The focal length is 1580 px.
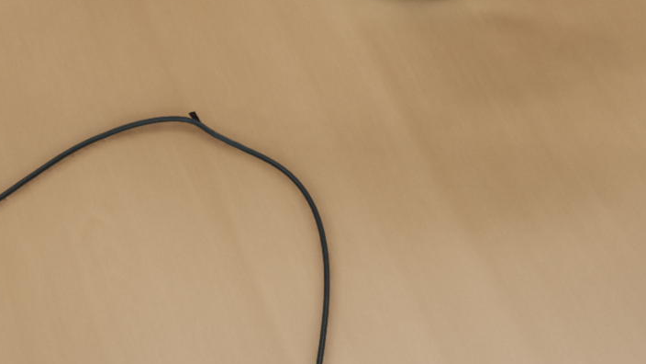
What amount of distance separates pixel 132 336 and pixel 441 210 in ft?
0.783

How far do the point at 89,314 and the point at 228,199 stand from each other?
0.137 m

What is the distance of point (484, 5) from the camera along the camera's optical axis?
4.134 ft

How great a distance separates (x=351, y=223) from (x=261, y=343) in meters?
0.122

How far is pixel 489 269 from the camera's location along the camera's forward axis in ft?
3.497

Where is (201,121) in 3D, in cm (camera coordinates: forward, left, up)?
(114.4, 8.8, 4.3)

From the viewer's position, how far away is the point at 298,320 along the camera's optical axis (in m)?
1.023

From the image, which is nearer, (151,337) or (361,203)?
(151,337)

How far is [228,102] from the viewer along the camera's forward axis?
3.807ft

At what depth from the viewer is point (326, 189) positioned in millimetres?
1106

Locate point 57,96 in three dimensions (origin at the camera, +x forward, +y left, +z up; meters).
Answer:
(1.151, 0.193, 0.062)

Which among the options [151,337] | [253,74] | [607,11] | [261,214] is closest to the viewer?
[151,337]

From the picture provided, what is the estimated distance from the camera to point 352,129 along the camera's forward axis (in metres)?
1.151

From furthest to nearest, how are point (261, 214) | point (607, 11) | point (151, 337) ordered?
point (607, 11) → point (261, 214) → point (151, 337)

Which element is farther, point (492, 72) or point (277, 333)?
point (492, 72)

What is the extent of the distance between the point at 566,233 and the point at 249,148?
23.0 centimetres

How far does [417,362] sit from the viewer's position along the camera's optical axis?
1.007 metres

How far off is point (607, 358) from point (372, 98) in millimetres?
275

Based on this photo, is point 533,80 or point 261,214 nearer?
point 261,214

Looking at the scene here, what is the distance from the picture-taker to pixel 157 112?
1147mm

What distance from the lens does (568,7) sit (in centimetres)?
126.7

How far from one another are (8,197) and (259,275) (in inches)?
7.17

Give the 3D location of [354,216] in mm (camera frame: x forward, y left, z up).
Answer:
(1091, -22, -24)
